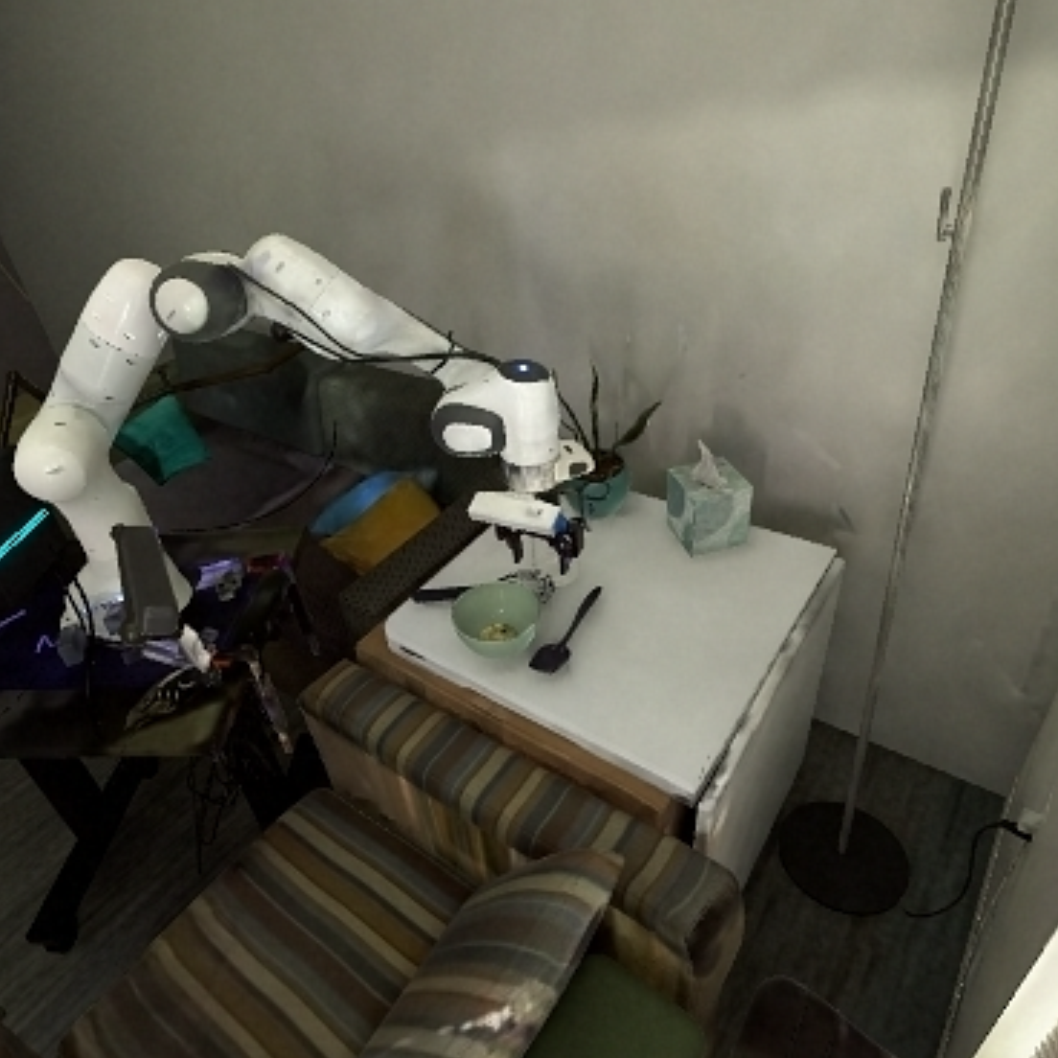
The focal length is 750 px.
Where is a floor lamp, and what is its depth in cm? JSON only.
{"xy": [878, 875], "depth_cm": 152.9}
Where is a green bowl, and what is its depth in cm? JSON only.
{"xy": [501, 602], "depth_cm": 131.9}
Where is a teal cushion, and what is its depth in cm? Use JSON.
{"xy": [165, 447], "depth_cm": 239.6}
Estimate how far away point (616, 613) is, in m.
1.308
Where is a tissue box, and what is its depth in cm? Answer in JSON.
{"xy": [702, 530], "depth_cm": 137.1}
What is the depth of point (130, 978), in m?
1.170
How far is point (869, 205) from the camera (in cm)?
122.4
